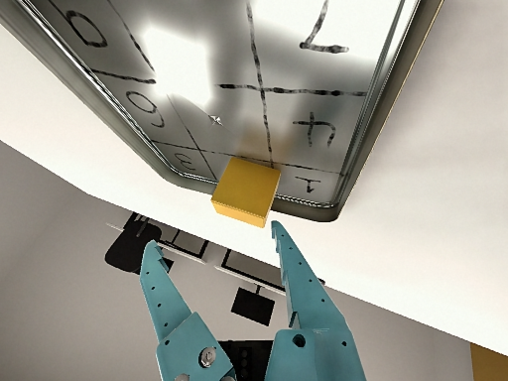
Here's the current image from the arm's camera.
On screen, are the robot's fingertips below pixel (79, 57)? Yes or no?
yes
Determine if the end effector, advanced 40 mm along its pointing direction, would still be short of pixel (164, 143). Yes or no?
yes
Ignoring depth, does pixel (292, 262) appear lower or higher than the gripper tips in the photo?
lower
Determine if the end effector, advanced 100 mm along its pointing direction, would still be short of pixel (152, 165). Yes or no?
no
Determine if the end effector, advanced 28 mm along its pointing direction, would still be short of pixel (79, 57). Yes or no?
yes
